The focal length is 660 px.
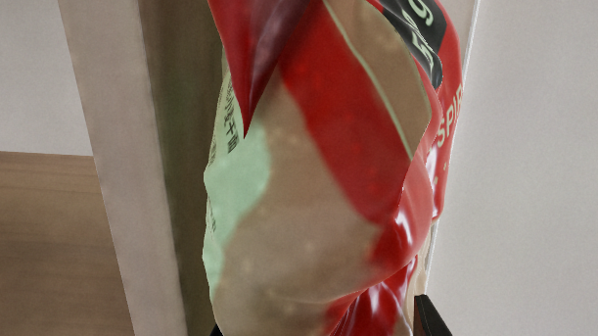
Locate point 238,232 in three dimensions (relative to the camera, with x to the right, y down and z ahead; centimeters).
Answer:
(-1.1, 1.1, 11.6)

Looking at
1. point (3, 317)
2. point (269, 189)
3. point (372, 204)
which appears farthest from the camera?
point (3, 317)

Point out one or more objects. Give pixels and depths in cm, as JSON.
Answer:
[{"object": "red pasta bag", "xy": [253, 34], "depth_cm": 10.8}]

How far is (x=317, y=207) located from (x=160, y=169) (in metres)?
0.044

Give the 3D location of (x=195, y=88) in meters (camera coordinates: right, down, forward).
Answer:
(-0.024, -0.019, 0.155)

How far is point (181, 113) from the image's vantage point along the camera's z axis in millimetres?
143

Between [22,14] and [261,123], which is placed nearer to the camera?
[261,123]

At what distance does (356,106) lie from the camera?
93mm

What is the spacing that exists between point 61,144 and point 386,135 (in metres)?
0.522

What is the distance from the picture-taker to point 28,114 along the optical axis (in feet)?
1.785

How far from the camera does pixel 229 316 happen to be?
0.126 meters

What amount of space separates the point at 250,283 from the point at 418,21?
83mm

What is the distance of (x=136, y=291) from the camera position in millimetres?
153

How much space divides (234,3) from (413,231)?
46 mm

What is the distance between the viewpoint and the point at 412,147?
0.080 m

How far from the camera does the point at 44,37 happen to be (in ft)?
1.631

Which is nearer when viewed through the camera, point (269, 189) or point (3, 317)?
point (269, 189)

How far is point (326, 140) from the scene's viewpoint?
0.327ft
